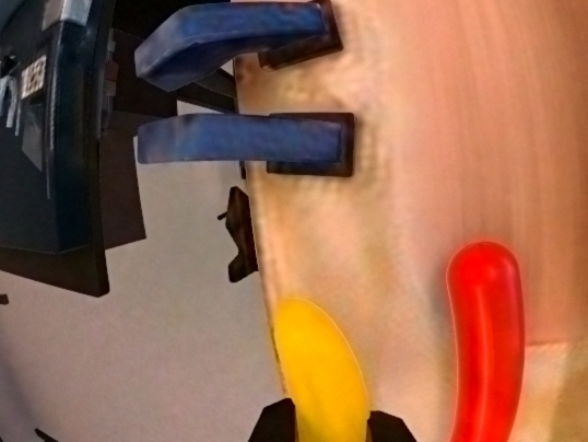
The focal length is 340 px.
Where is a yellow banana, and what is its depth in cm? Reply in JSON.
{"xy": [319, 360], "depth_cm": 10.8}
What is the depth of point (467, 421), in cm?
11.6
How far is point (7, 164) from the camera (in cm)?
26.2
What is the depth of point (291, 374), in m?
0.111
